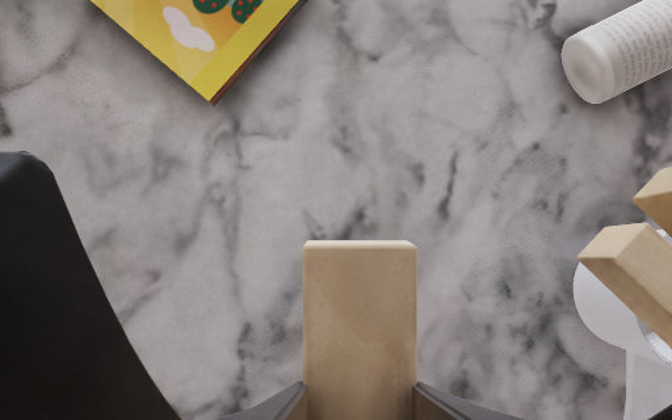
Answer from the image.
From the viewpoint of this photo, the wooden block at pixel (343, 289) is 11.8 centimeters away.
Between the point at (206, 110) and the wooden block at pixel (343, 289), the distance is 13.8 centimeters.
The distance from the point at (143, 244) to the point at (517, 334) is 15.6 centimeters.
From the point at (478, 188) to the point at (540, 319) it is 5.8 centimeters.
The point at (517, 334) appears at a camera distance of 22.0 centimeters.
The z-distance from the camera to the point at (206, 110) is 22.9 centimeters.
